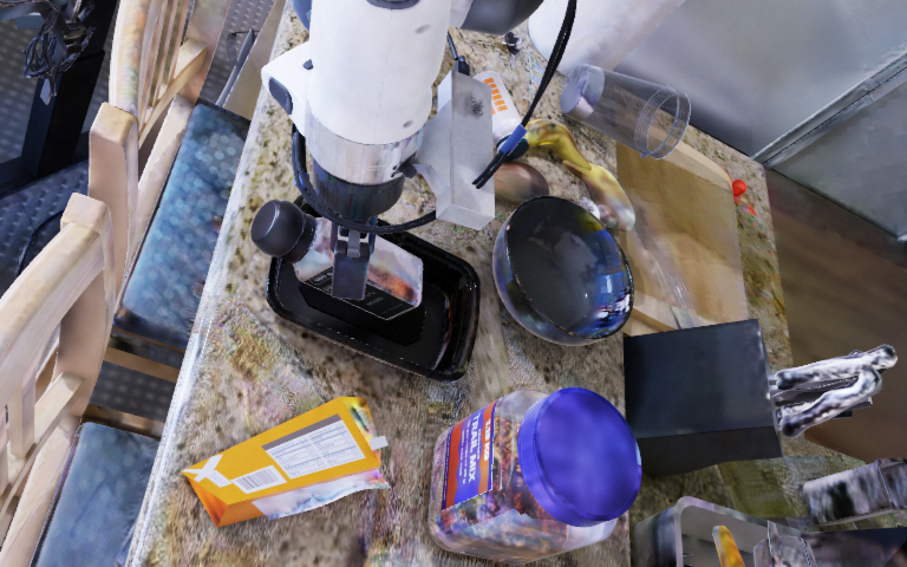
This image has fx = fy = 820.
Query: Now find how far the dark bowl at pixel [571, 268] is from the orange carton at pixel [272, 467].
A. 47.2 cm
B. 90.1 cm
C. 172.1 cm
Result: A
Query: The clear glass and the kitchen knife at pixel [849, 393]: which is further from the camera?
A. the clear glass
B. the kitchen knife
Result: A
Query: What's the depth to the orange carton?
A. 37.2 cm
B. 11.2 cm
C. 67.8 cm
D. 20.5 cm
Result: C
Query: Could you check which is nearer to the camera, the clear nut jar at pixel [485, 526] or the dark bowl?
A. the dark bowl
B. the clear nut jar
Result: B
